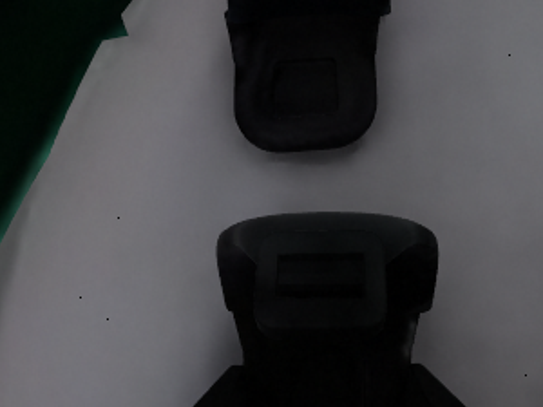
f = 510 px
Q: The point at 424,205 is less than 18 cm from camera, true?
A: Yes
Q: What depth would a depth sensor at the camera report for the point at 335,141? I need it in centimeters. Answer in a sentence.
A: Seen from the camera, the point at 335,141 lies at a depth of 12.7 cm.
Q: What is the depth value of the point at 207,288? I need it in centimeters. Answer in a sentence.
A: The z-distance from the camera to the point at 207,288 is 13.0 cm.
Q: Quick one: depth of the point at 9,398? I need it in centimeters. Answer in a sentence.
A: The z-distance from the camera to the point at 9,398 is 13.2 cm.
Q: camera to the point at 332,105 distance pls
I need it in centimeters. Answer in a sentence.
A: The camera sees the point at 332,105 at a depth of 13.0 cm.
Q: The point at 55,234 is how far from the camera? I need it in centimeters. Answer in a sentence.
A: From the lens, the point at 55,234 is about 13.9 cm away.
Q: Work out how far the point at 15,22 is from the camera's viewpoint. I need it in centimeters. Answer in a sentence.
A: The point at 15,22 is at a depth of 15.8 cm.
